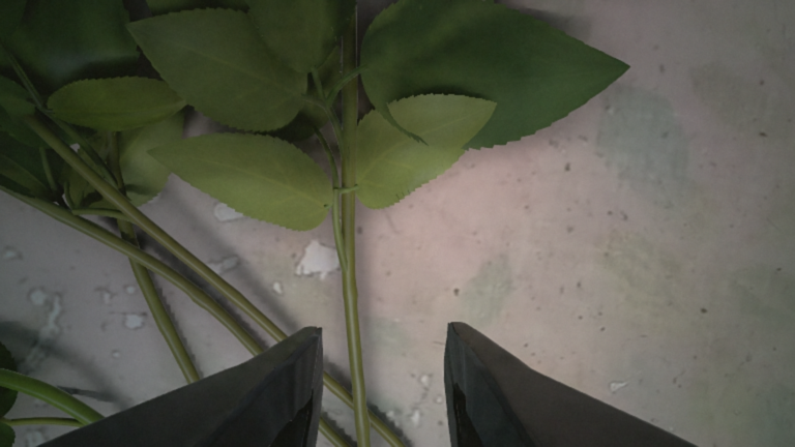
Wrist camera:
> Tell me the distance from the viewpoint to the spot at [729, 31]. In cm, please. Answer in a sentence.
In camera coordinates, the spot at [729, 31] has a depth of 18.1 cm.
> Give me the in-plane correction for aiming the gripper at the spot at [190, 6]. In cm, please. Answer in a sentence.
You point straight at the spot at [190, 6] after moving 5.2 cm left and 7.2 cm up.
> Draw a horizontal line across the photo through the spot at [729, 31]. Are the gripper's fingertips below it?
Yes.
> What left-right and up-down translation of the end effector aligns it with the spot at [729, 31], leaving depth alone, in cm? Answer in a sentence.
To aim the arm at the spot at [729, 31], jog it 12.2 cm right and 6.6 cm up.
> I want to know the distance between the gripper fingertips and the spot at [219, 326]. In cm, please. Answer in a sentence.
Measured from the fingertips, the spot at [219, 326] is 10.4 cm away.
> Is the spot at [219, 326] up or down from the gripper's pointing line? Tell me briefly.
Move the gripper down.
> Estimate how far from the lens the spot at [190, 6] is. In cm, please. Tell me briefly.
The scene depth at the spot at [190, 6] is 13.4 cm.
